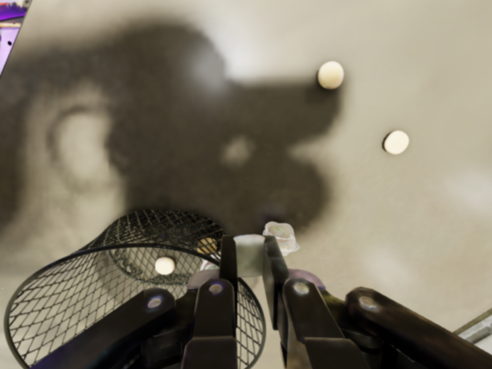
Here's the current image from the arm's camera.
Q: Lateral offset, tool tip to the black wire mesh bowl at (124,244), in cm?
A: Left: 7.8 centimeters.
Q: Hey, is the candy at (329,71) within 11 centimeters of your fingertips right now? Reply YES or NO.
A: NO.
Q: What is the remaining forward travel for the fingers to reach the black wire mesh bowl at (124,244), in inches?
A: 0.9 inches.
